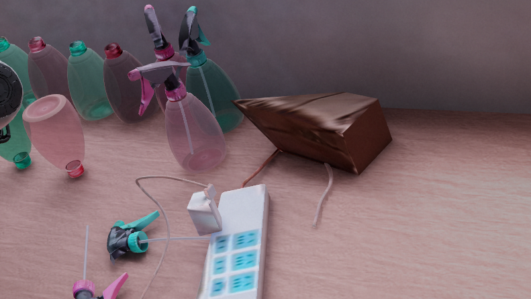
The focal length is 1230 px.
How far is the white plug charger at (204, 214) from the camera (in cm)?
171.6
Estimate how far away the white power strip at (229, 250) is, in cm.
171.8
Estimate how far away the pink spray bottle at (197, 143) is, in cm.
194.0
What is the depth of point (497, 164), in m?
1.708
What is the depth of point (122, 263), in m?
1.764
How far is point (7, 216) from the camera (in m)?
1.948
